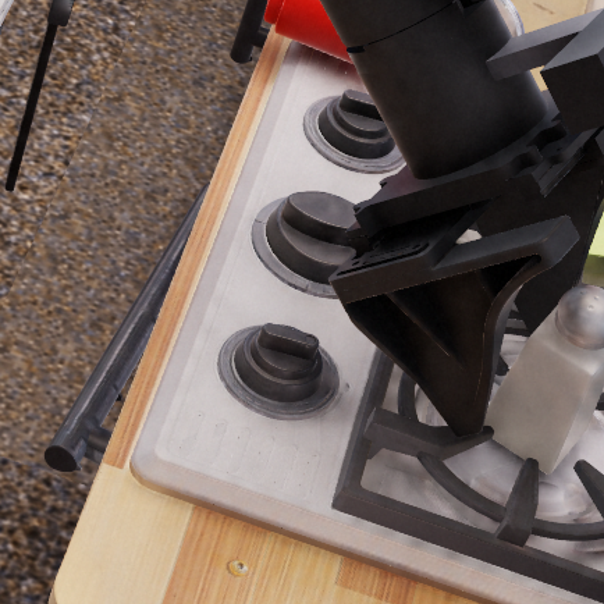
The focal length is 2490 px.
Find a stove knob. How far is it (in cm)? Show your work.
Position in the image: (284, 348)
Edges: (233, 362), (322, 362)
Apparent size = 322 - 233 = 89 px
Actual size ≈ 3.5 cm
Distance = focal length × actual size / apparent size = 2490 × 3.5 / 89 = 97.9 cm
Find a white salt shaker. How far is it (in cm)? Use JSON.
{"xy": [582, 350], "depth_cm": 95.2}
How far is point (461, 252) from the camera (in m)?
0.90
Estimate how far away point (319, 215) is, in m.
1.03
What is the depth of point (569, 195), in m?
0.97
